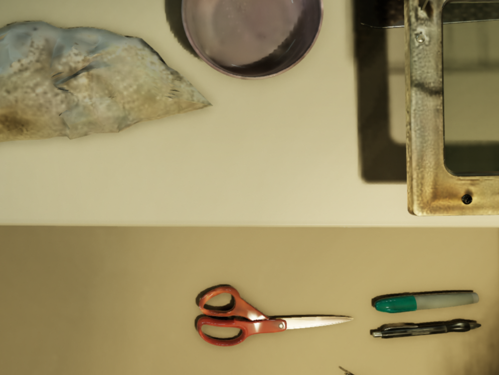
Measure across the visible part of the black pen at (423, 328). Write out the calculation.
True size ≈ 14.4 cm
Edge pixels: (372, 333), (480, 324)
Size in the image = √((480 - 372)² + (333 - 324)²) = 108 px
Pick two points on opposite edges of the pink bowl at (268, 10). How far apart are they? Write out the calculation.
True size ≈ 11.8 cm
Edge pixels: (181, 10), (323, 10)
Size in the image = 323 - 181 = 142 px
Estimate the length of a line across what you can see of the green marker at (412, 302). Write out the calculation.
True size ≈ 13.9 cm
Edge pixels: (374, 307), (478, 295)
Size in the image = √((478 - 374)² + (307 - 295)²) = 105 px
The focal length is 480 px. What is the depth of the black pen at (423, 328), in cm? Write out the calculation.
Depth = focal length × true size / size in the image = 480 × 14.4 / 108 = 64.0 cm
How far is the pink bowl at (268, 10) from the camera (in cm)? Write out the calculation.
Depth = focal length × true size / size in the image = 480 × 11.8 / 142 = 39.9 cm
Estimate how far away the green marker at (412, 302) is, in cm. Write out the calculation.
Depth = focal length × true size / size in the image = 480 × 13.9 / 105 = 63.5 cm
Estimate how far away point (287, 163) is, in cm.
43.5
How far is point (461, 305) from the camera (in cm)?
63.5
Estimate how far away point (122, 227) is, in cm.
65.2
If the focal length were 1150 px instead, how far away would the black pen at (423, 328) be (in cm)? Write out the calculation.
Depth = focal length × true size / size in the image = 1150 × 14.4 / 108 = 153.3 cm
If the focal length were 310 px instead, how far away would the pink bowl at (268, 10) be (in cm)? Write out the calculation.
Depth = focal length × true size / size in the image = 310 × 11.8 / 142 = 25.8 cm
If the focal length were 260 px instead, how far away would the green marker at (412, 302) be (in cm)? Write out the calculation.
Depth = focal length × true size / size in the image = 260 × 13.9 / 105 = 34.4 cm
